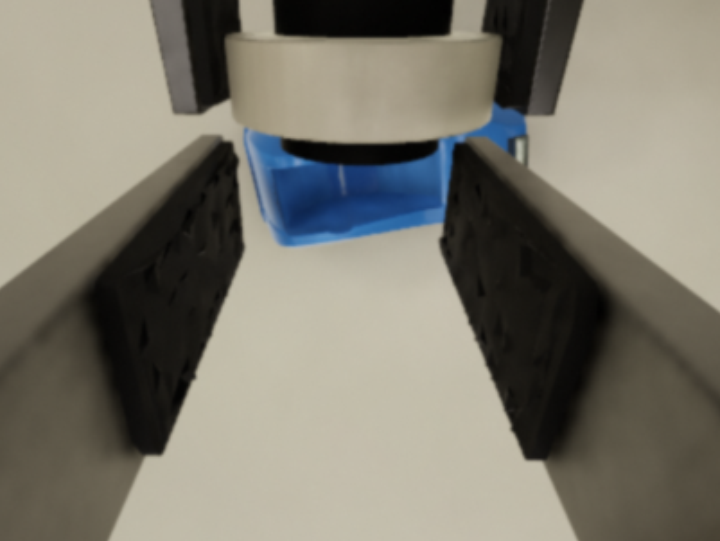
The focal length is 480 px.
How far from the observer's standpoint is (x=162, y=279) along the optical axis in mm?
51

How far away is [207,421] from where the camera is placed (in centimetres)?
26.7

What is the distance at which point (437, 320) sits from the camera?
0.782 ft

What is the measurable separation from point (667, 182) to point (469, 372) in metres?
0.125

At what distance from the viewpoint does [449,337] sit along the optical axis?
0.243 m

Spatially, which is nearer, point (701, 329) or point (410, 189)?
point (701, 329)

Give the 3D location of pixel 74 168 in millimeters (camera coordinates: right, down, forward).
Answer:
(-120, -43, 196)

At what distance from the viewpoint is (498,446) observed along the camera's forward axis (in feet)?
0.926

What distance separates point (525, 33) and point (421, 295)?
0.172 metres

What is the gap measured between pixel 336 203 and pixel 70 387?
0.522 feet

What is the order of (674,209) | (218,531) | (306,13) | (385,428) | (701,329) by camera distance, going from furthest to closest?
1. (218,531)
2. (385,428)
3. (674,209)
4. (306,13)
5. (701,329)

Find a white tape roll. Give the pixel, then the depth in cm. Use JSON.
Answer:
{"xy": [395, 94], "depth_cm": 5.8}

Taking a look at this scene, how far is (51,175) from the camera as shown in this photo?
197mm

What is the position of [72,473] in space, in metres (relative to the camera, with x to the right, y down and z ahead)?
(-0.023, 0.016, 0.037)

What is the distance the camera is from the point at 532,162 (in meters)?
0.202

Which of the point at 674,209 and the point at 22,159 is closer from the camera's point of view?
the point at 22,159

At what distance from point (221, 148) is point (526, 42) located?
1.92 inches

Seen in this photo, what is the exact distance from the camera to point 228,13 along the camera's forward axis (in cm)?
7.4
